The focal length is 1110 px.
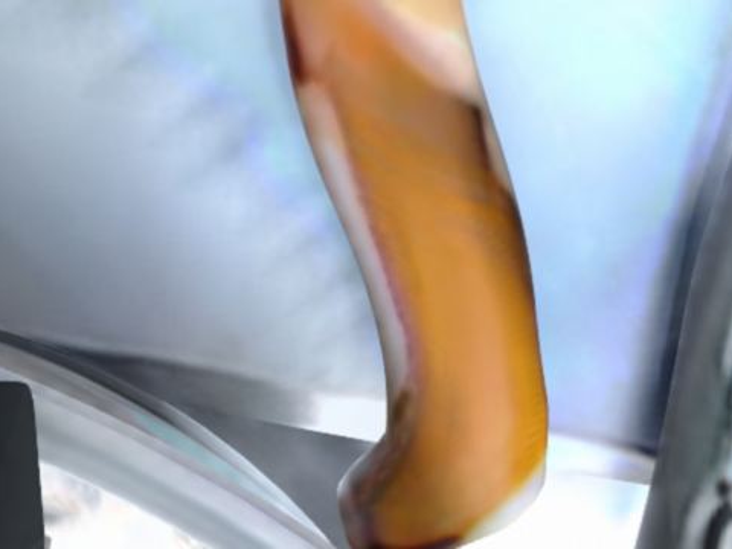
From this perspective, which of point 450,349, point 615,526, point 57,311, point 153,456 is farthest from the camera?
point 615,526

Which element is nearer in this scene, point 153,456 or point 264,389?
point 153,456

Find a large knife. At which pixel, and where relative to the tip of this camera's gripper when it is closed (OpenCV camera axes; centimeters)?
(476, 443), offset (1.7, 1.7, 12.3)

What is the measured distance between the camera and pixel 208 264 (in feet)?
0.713

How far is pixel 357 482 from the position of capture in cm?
21.2

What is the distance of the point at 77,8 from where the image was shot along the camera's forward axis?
20.3 centimetres

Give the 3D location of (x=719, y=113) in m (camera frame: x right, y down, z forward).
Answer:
(0.067, -0.031, 0.210)

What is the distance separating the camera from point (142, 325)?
22.1cm

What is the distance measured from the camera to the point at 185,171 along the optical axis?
21.2 cm

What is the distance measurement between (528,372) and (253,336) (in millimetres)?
56

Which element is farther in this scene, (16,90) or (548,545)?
(548,545)

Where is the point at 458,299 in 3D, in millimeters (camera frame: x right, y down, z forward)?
(16, 4, 197)

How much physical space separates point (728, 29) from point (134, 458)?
5.57 inches

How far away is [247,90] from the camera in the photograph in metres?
0.208

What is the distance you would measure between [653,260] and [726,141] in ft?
0.087

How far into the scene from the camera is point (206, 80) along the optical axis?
0.207 meters

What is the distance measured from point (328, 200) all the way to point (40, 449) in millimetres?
102

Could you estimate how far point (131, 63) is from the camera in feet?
0.676
